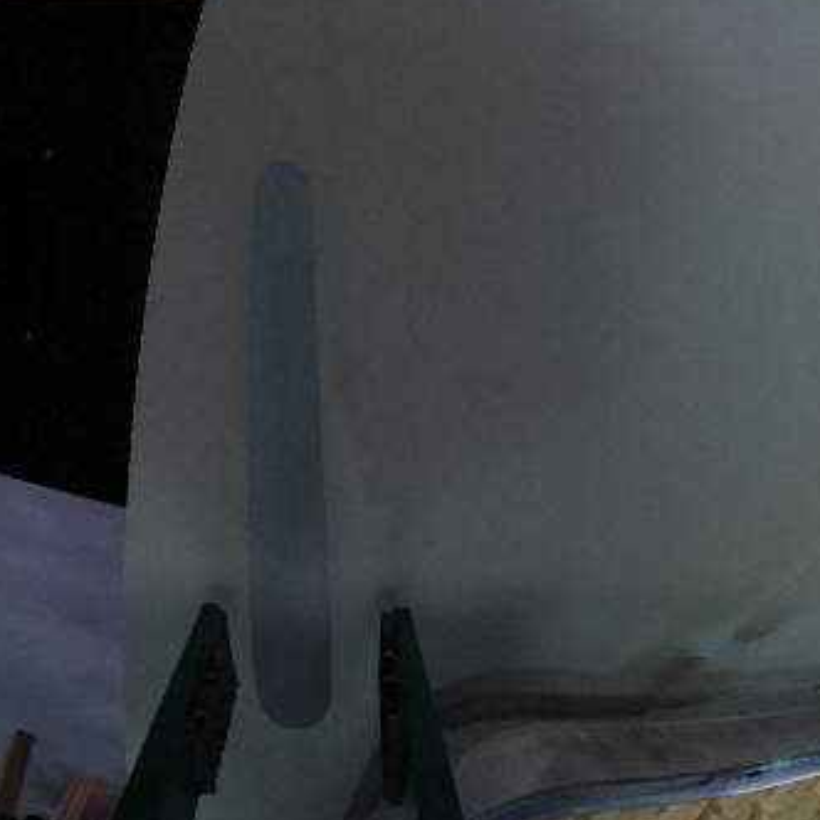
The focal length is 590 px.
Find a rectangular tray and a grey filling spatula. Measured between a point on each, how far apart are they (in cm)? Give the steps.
Rectangular tray: pixel (715, 759), depth ~ 14.0 cm
Grey filling spatula: pixel (292, 463), depth ~ 14.2 cm
Offset in the image plane ~ 17.6 cm
Depth offset = 14.2 - 14.0 = 0.2 cm
Straight-line distance = sqrt(offset in the image plane**2 + depth offset**2) = sqrt(17.6**2 + 0.2**2) = 17.6 cm
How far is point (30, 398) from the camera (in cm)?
49.9
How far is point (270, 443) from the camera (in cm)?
14.1
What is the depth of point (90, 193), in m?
0.455
